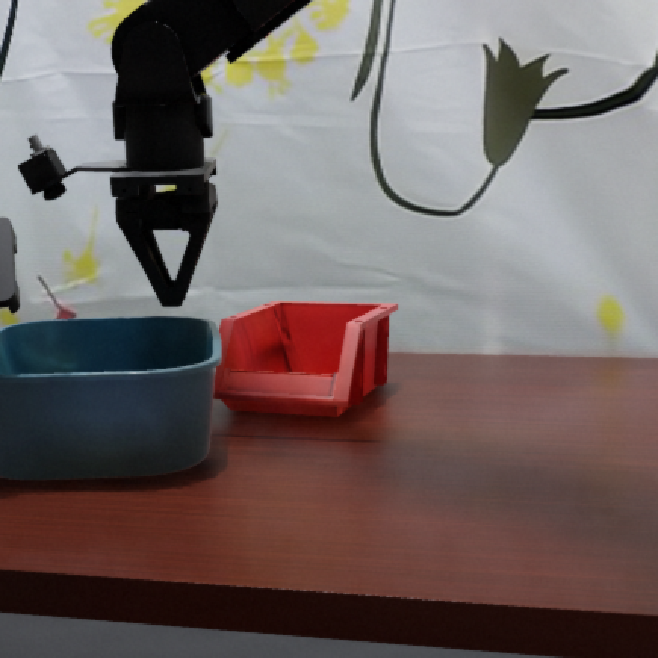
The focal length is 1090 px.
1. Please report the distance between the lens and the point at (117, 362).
Around 84.6 cm.
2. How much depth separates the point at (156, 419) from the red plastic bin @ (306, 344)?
Around 29.8 cm.
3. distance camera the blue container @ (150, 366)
Around 84.9 cm.
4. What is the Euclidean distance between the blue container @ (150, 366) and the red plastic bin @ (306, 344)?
Around 14.5 cm.
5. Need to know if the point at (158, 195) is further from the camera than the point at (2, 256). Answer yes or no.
Yes.
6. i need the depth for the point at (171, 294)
Around 79.6 cm.
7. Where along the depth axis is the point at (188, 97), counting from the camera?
Around 73.7 cm.
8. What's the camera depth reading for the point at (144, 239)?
Around 78.3 cm.
